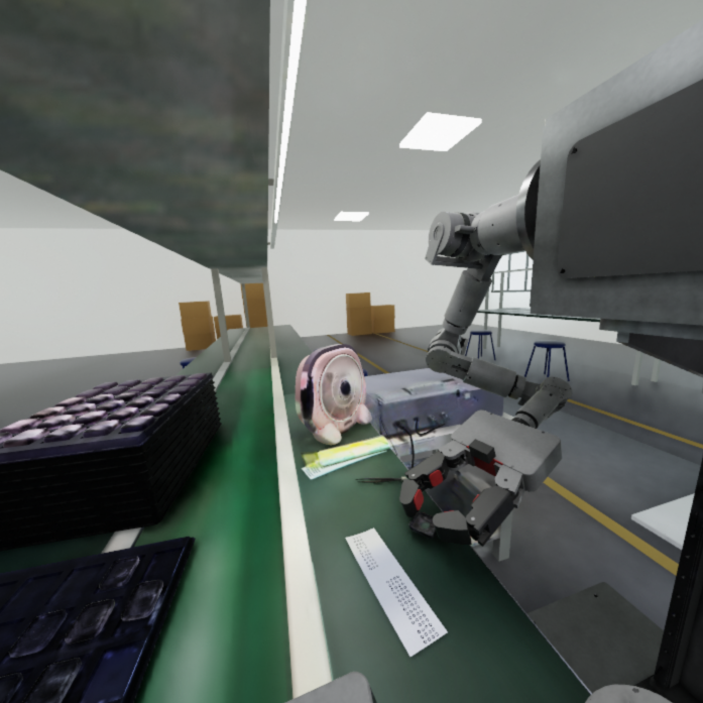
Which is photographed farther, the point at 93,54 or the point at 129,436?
the point at 129,436

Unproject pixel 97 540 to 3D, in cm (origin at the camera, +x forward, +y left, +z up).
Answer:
(56.2, 49.3, -36.7)

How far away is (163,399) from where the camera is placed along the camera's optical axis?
0.725 meters

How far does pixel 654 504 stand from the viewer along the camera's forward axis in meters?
1.534

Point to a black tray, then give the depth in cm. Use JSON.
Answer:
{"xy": [93, 693], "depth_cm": 32.8}

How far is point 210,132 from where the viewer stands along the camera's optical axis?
1.150ft

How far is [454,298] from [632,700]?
656 mm

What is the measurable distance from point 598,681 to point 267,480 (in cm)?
78.9

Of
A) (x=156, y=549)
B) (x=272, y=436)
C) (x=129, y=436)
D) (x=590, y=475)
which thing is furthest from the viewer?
(x=590, y=475)

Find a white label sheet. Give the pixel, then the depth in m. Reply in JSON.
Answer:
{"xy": [371, 548], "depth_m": 0.509}

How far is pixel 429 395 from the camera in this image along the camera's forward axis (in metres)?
1.087

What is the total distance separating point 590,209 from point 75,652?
2.672 feet

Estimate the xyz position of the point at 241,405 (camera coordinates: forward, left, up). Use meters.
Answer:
(1.241, 0.469, -0.236)

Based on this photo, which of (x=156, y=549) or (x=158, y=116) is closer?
(x=158, y=116)

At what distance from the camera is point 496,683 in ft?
1.076

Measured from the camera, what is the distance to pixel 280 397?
4.232ft

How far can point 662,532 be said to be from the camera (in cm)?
133.9

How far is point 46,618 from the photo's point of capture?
405 mm

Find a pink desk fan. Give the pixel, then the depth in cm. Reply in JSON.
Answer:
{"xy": [330, 411], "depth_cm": 87.5}

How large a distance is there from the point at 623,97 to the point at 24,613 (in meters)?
0.972
